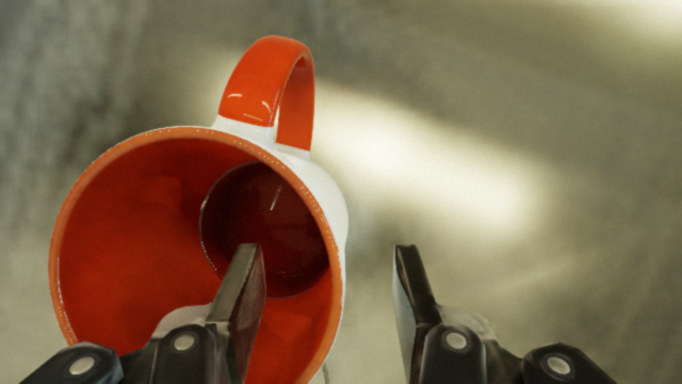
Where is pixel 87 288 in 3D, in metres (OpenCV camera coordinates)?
(-0.081, 0.031, 0.130)

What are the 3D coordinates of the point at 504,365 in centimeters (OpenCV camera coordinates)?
(3.4, 3.6, 8.5)

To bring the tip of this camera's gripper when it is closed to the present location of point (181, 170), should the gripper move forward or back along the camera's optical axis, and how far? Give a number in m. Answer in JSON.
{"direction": "forward", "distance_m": 0.021}

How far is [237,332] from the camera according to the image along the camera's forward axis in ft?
0.323

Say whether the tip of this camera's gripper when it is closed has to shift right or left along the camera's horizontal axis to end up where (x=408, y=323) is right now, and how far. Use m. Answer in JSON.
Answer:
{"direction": "right", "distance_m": 0.021}

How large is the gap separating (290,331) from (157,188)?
0.074 metres

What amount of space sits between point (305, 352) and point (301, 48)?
10.0 cm

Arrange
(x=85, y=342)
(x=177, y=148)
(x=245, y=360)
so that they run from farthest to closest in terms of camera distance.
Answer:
(x=177, y=148)
(x=245, y=360)
(x=85, y=342)

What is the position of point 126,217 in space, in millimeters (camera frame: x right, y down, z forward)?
(-76, 9, 143)

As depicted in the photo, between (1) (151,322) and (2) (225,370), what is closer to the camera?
(2) (225,370)

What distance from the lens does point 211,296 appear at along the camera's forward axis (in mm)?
183

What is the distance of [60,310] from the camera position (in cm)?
12.0

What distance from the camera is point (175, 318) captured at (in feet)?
0.323

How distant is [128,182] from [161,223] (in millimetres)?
36

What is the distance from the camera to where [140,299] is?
0.150 m

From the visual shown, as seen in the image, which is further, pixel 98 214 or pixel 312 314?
pixel 312 314

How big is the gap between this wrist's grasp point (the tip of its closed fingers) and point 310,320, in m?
0.030

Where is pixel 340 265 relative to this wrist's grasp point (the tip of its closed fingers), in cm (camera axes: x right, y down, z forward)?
(0.4, -0.4, -2.1)

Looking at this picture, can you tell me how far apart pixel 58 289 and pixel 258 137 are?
0.245ft

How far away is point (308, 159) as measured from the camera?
19.7cm

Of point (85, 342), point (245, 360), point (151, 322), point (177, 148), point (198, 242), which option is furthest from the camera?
point (198, 242)

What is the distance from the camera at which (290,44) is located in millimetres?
137

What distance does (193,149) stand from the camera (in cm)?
13.5

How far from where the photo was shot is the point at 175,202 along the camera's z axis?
6.67 inches

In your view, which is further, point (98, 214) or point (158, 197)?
point (158, 197)

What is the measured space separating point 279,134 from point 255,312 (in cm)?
10.1

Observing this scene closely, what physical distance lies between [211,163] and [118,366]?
9.6cm
